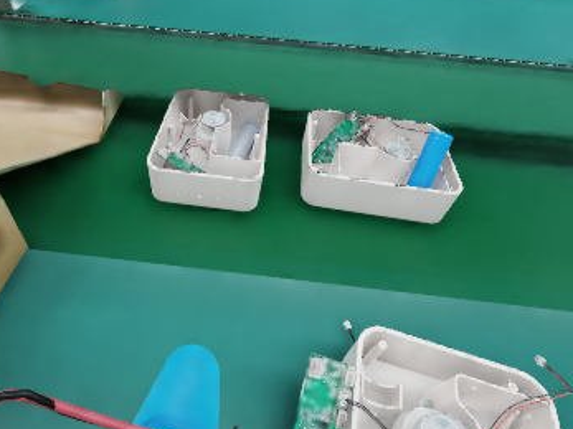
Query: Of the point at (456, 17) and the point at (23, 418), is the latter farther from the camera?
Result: No
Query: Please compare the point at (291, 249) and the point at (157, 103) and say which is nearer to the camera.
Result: point at (291, 249)
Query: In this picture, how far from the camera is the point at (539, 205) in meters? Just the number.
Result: 0.408
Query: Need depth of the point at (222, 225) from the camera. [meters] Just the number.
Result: 0.320
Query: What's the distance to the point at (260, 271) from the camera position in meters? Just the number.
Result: 0.296
